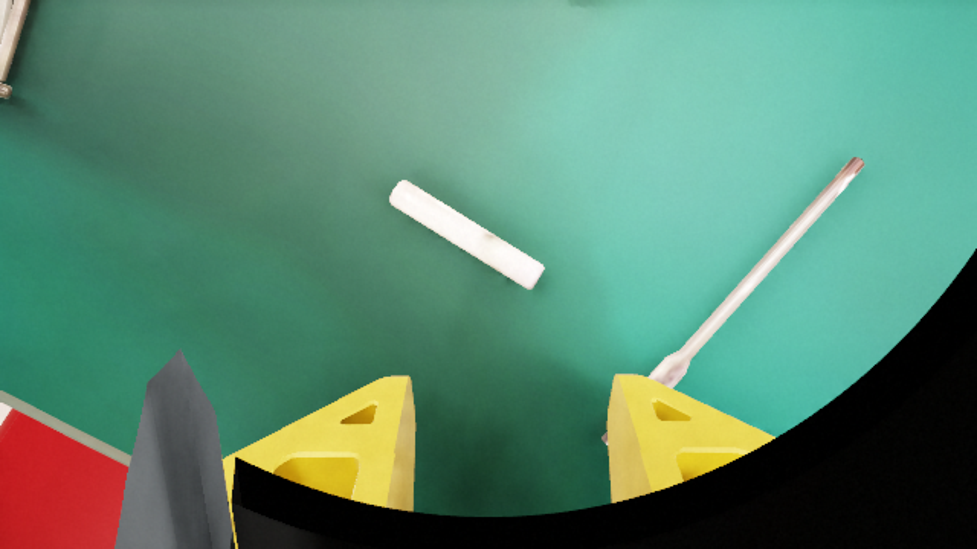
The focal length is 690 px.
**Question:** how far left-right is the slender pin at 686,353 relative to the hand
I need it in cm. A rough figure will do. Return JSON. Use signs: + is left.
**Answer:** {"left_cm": -3}

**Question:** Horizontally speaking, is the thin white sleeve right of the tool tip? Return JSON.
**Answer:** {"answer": false}

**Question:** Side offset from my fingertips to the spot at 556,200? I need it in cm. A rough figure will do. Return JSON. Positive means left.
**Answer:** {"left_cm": -1}

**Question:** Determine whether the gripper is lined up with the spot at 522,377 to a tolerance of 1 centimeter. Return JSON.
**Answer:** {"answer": false}

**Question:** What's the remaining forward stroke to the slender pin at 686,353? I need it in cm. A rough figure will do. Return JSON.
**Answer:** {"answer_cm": 2}

